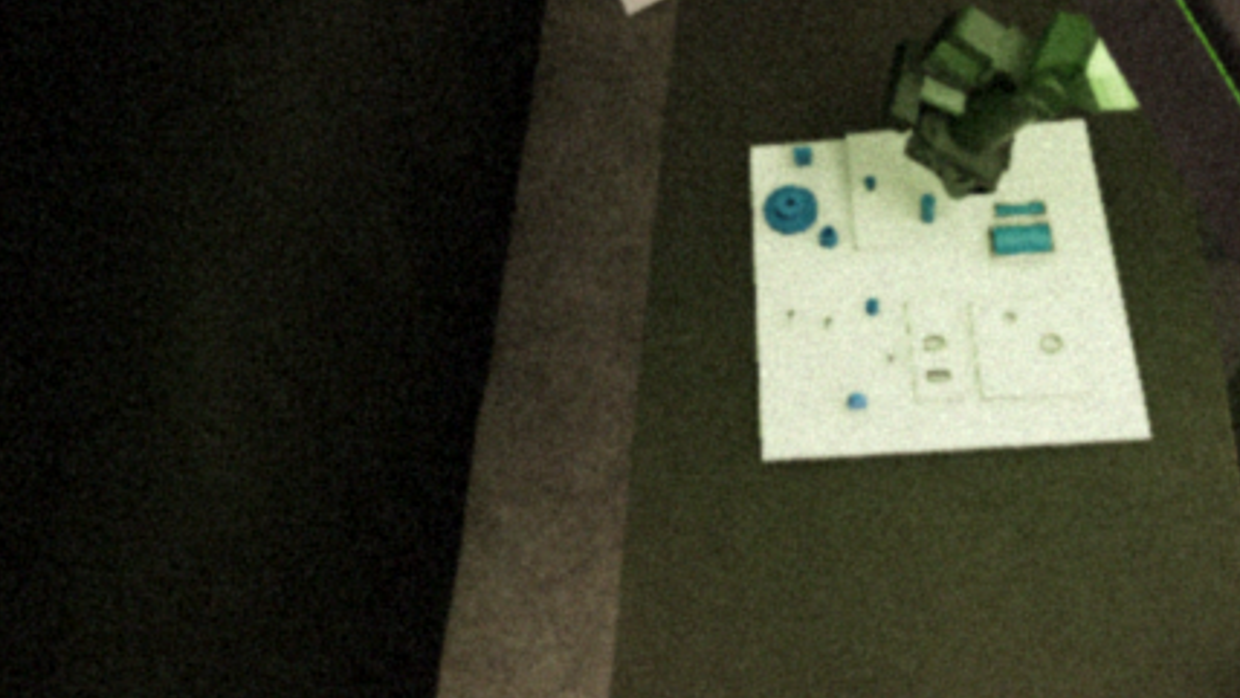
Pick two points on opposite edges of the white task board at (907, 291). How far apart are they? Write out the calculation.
Physical size ~ 38.3 cm
Edges: (756, 300), (1117, 279)
Size in the image = sqrt((1117 - 756)**2 + (300 - 279)**2) = 362 px
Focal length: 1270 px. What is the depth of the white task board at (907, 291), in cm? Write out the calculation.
Distance = focal length * physical size / size in the image = 1270 * 38.3 / 362 = 134.4 cm
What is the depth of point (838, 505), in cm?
125.8
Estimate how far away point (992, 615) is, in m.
1.184
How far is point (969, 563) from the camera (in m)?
1.212
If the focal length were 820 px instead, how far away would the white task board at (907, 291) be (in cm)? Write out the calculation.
Distance = focal length * physical size / size in the image = 820 * 38.3 / 362 = 86.8 cm
